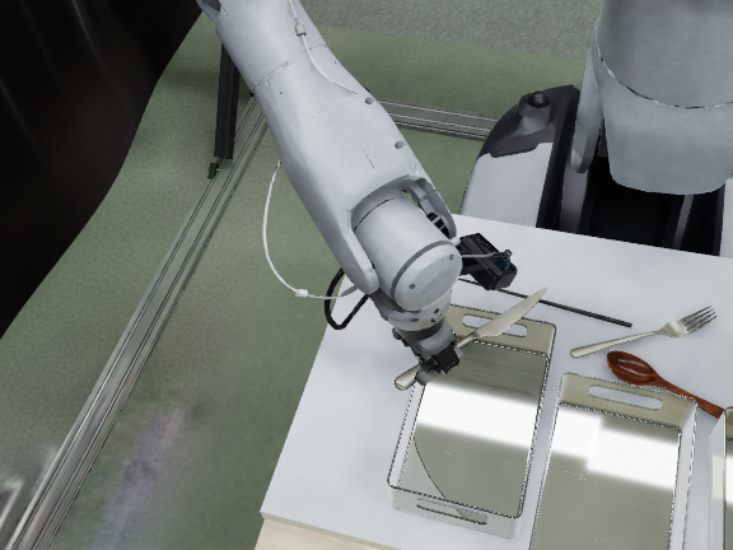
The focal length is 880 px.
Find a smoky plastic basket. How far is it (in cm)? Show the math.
Location: (594, 476)
Edges: (544, 459), (690, 487)
Span in the image = sqrt((690 - 544)^2 + (487 - 459)^2) = 149 px
Physical span: about 16.7 cm
Depth = focal length * physical span / span in the image = 880 * 16.7 / 149 = 98.6 cm
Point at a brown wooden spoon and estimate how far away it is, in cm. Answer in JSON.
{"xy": [629, 372], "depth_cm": 112.4}
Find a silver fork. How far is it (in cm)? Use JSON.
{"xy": [681, 327], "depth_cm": 114.9}
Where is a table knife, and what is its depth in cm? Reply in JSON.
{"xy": [491, 326], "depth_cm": 105.5}
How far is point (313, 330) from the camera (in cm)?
197.8
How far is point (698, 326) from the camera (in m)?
1.138
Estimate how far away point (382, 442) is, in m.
1.118
